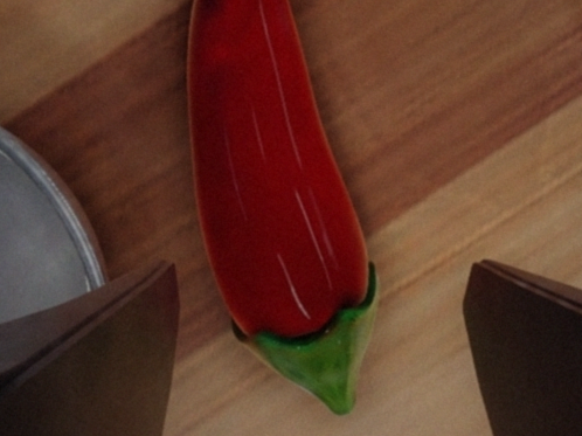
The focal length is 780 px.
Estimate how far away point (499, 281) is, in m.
0.103
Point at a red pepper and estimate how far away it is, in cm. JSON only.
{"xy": [282, 209], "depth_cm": 13.0}
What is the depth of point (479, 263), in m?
0.115
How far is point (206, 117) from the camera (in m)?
0.135
